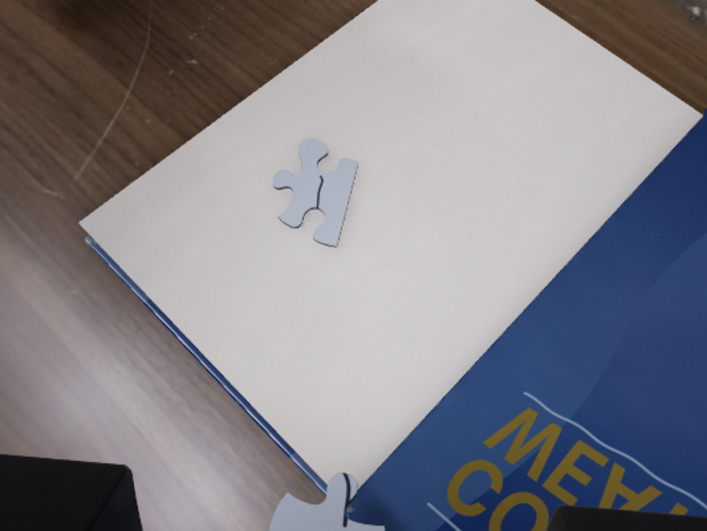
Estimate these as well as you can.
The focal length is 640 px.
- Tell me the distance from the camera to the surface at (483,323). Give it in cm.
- 25 centimetres
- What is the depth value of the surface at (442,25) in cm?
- 31 centimetres
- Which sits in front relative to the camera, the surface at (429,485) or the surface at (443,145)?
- the surface at (429,485)
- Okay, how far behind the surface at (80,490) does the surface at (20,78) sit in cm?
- 26 centimetres
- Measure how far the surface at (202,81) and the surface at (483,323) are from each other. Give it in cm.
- 18 centimetres
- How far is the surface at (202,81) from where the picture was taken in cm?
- 32 centimetres
